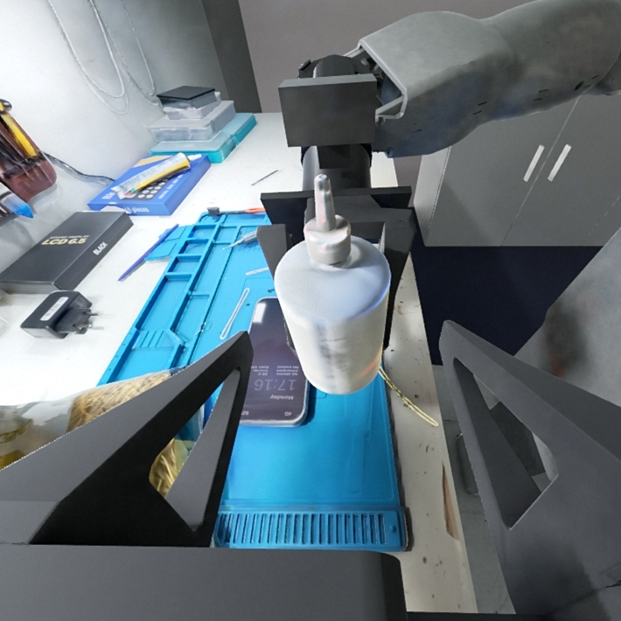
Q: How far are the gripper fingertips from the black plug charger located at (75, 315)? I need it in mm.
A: The gap is 385 mm.
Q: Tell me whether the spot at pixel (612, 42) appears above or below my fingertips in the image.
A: In the image, the spot at pixel (612, 42) is above the fingertips.
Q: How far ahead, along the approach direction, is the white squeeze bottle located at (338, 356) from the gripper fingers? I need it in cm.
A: About 1.5 cm, forward only.
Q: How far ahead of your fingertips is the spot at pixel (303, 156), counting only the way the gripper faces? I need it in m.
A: The spot at pixel (303, 156) is 0.164 m ahead.
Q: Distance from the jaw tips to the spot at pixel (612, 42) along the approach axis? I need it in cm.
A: 28.6 cm more.
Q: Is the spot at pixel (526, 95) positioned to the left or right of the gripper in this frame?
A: I'd say right.
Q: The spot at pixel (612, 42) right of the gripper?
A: yes
